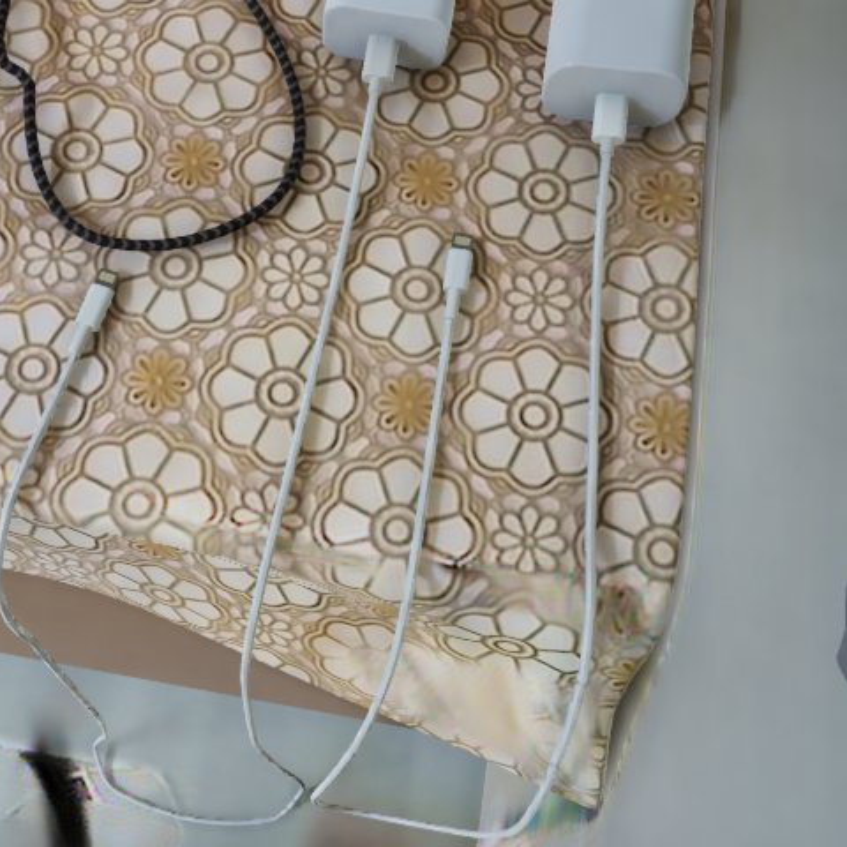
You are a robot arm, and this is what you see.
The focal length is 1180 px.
Prompt: how much left or right till im lined up with the phone cable plug at (463, 258)
Response: 5.8 centimeters to the right

Prompt: How far are the fingers' ends from the black braided cable at (254, 210)?
Response: around 31.0 centimeters

Prompt: sideways move needed to align with pixel (696, 678)?
Response: 11.4 centimeters to the right

Prompt: Tell me the sideways offset of pixel (163, 443) relative to the end effector.
Response: 3.5 centimeters to the left

Prompt: The gripper needs to line up with pixel (685, 546); what side-to-side move does that take?
Response: 12.1 centimeters to the right

